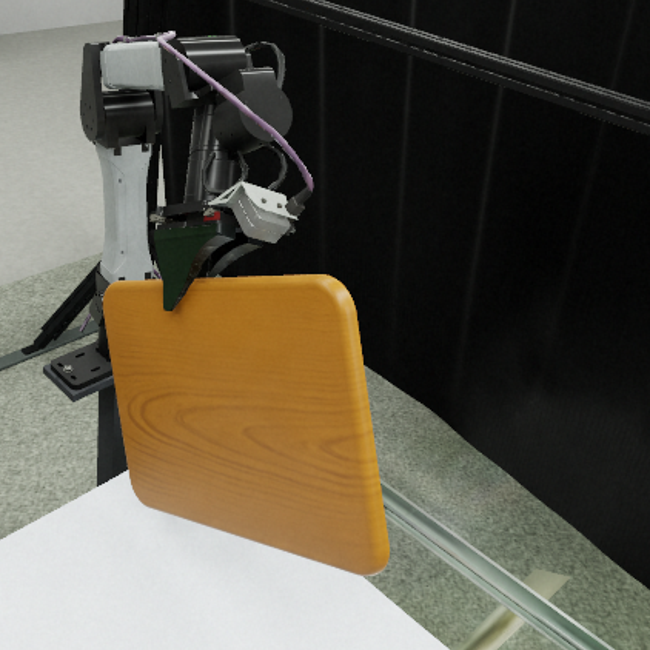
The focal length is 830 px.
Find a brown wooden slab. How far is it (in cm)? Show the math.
Position in the image: (231, 430)
Edges: (225, 277), (262, 544)
Size in the image = √((262 − 225)² + (544 − 277)²) = 270 px
Physical size ≈ 26.2 cm
Depth = focal length × physical size / size in the image = 830 × 26.2 / 270 = 80.5 cm
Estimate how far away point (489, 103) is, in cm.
170.6
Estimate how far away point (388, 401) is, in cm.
226.2
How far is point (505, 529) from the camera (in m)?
1.902
